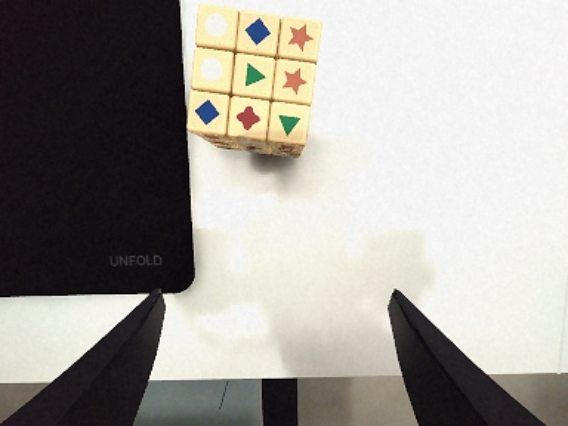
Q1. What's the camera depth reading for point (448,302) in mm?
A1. Roughly 195 millimetres from the viewpoint.

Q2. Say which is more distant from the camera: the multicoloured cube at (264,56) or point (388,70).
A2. Point (388,70) is further.

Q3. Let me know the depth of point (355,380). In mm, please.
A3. 1009 millimetres.

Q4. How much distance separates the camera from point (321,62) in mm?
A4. I'd say 178 millimetres.

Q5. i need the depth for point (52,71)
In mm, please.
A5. Close to 173 millimetres.

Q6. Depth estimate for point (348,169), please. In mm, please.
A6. Around 185 millimetres.

